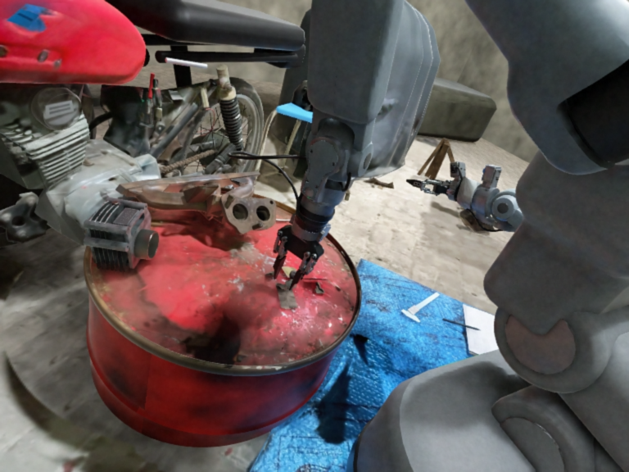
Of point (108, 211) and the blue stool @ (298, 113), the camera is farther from the blue stool @ (298, 113).
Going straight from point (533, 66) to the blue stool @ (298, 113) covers 119.1cm.
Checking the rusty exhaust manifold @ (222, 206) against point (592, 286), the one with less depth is point (592, 286).
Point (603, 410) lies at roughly 46.8cm from the camera.
